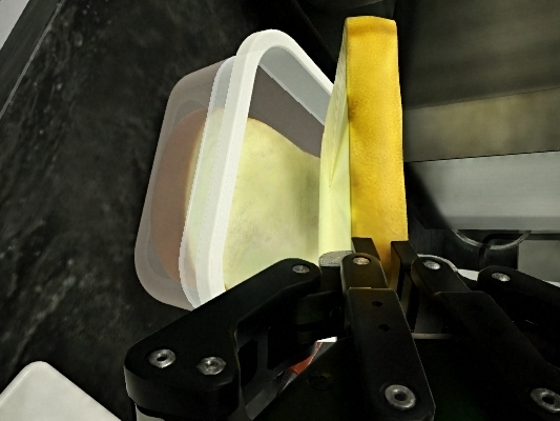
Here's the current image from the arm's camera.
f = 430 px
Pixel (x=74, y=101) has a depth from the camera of 17.8 centimetres.
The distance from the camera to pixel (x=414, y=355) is 8.0 centimetres.
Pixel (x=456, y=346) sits 9.4 centimetres from the camera.
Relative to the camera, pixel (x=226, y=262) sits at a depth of 21.8 centimetres.
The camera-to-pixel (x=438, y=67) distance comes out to 38.8 centimetres.
